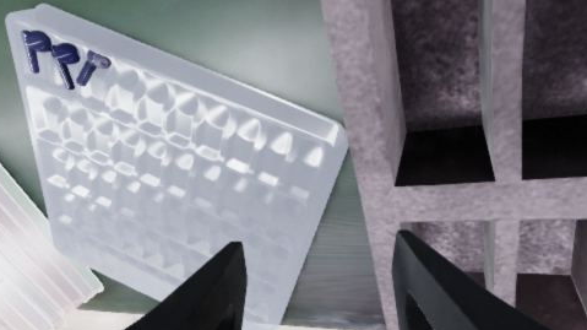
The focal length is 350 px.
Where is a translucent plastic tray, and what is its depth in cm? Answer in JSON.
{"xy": [244, 176], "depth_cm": 25.5}
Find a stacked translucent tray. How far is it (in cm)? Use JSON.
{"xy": [36, 233], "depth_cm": 38.5}
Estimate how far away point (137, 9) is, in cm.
24.2
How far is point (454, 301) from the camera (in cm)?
5.3
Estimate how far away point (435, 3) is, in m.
0.176
